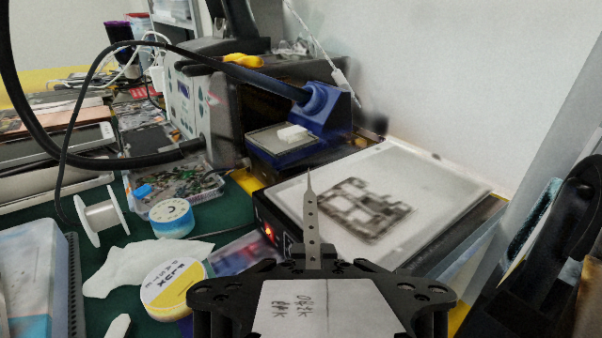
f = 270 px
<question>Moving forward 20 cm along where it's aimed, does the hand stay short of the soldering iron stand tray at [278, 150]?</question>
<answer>nope</answer>
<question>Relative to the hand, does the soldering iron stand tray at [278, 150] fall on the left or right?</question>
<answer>My answer: left.</answer>
